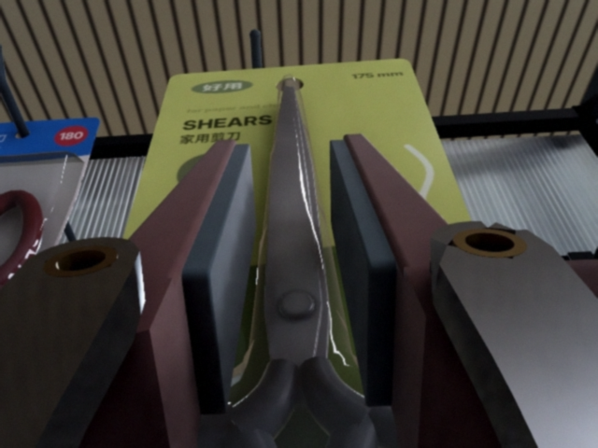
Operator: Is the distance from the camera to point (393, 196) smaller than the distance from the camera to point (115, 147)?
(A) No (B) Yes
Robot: B
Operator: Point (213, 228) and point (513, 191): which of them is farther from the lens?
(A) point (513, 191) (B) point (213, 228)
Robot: A
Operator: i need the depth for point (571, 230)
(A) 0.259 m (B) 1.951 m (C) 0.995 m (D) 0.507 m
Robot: D
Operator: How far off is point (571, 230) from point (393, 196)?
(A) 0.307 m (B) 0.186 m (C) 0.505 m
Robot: C
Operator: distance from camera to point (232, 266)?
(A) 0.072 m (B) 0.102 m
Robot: A
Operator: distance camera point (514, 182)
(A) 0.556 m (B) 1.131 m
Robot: A
